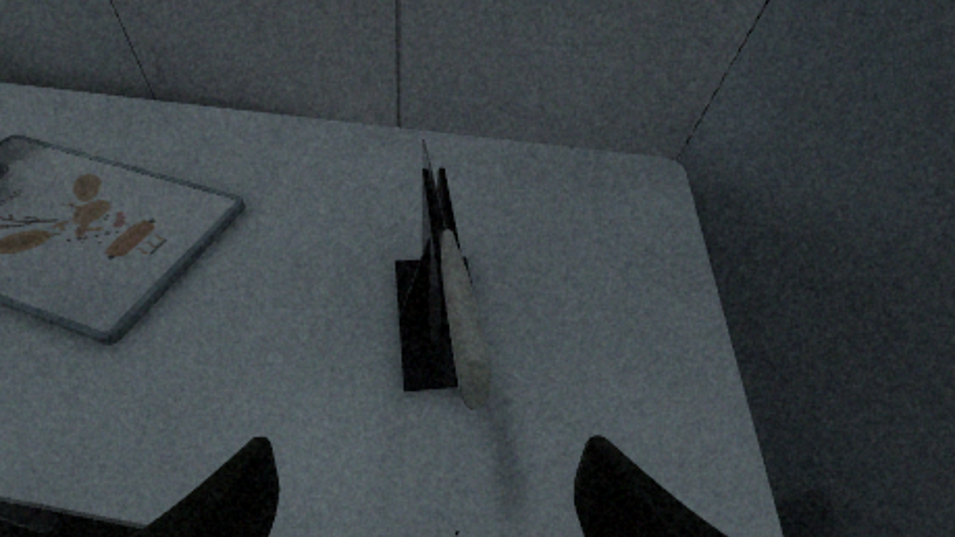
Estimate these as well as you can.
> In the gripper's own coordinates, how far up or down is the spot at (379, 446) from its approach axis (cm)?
15.0 centimetres down.
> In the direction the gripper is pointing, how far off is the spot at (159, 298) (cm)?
33.5 centimetres.
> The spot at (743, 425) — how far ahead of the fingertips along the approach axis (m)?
0.229 metres.
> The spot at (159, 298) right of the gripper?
No.
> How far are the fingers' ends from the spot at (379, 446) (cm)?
25.9 centimetres.
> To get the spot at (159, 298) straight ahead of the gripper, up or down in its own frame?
Down.
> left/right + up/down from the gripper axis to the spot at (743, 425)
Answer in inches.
10.6 inches to the right; 5.7 inches down.
